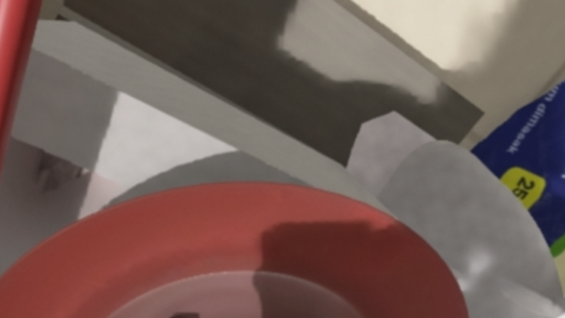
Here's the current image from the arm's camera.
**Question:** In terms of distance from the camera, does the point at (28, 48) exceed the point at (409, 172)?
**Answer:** no

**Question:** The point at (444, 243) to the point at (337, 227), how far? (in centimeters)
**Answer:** roughly 14.4 centimetres

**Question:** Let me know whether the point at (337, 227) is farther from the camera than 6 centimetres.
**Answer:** yes

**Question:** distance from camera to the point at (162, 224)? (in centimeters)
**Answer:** roughly 11.6 centimetres

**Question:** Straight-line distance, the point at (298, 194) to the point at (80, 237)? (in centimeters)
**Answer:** roughly 7.4 centimetres

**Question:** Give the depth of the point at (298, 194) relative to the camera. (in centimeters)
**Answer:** roughly 12.2 centimetres

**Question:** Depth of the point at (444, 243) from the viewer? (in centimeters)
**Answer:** roughly 24.4 centimetres

